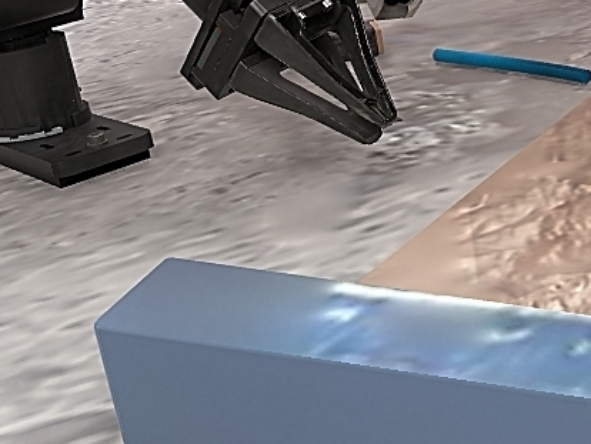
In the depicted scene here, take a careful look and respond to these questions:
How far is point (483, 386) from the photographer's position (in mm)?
348

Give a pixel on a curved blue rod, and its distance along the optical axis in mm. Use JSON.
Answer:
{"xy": [497, 62], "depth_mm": 890}

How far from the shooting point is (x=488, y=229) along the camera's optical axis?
0.559 metres

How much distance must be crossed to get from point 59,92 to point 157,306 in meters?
0.445

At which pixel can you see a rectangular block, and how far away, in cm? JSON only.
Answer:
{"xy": [417, 416], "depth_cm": 36.7}

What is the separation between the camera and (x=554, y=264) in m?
0.510

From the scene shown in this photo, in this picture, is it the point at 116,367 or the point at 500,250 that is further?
the point at 500,250

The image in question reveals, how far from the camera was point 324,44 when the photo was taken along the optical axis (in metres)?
0.678

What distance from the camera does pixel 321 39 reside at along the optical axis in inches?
26.77

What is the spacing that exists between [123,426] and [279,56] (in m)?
0.245

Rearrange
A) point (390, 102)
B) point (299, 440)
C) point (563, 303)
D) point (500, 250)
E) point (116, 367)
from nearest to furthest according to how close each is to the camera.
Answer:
point (299, 440)
point (116, 367)
point (563, 303)
point (500, 250)
point (390, 102)

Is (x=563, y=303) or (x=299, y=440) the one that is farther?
(x=563, y=303)

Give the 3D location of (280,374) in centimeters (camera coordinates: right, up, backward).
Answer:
(-0.5, -4.7, -39.4)

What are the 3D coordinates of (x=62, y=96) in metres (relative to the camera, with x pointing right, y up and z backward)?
(-0.152, 0.082, -0.862)

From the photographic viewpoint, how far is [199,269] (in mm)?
470

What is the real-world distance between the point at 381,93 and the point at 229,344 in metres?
0.276

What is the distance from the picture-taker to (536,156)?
0.641 metres

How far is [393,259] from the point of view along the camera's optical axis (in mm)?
547

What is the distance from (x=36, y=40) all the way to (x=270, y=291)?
0.467m
